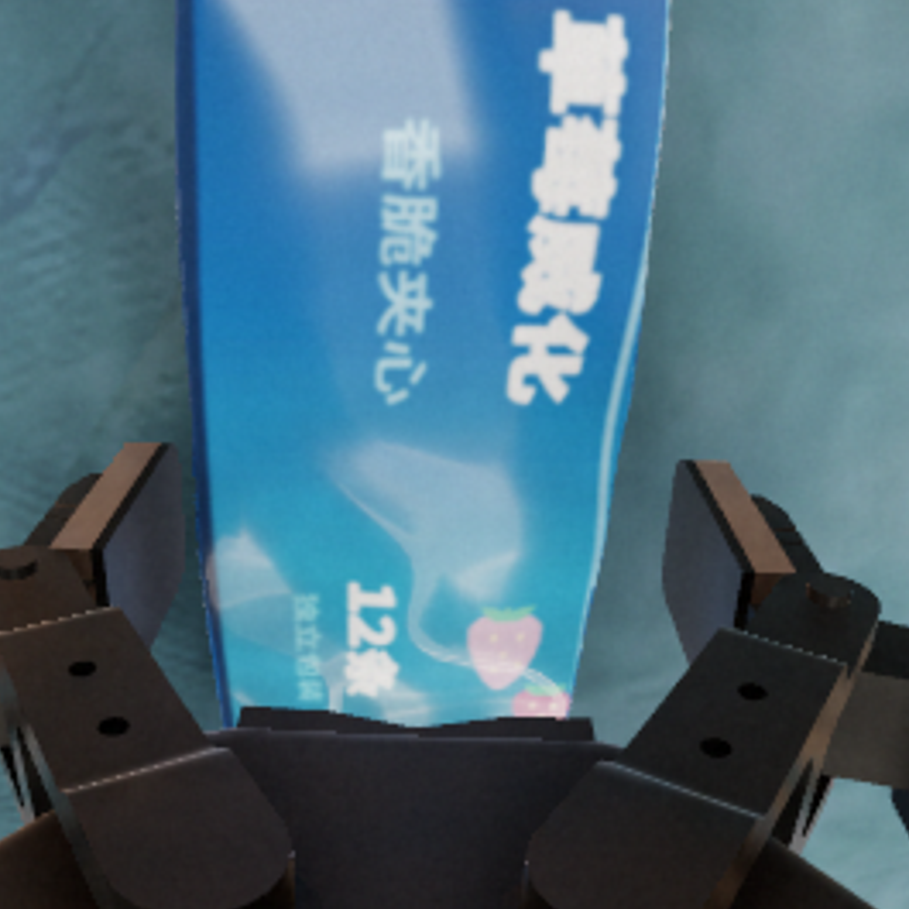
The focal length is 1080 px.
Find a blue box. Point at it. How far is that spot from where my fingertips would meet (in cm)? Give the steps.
Where the fingertips would meet: at (425, 508), depth: about 15.8 cm
Blue box: at (437, 492), depth: about 13.4 cm
Ahead = object depth - fingertip depth = 13.4 - 15.8 = -2.4 cm
Right of the fingertips: about 0.1 cm
Down from the fingertips: about -0.2 cm
Total distance = sqrt(ahead^2 + right^2 + down^2) = sqrt((-2.4)^2 + 0.1^2 + (-0.2)^2) = 2.4 cm
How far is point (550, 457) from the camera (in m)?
0.132
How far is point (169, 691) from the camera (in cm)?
8.4
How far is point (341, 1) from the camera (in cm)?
10.3
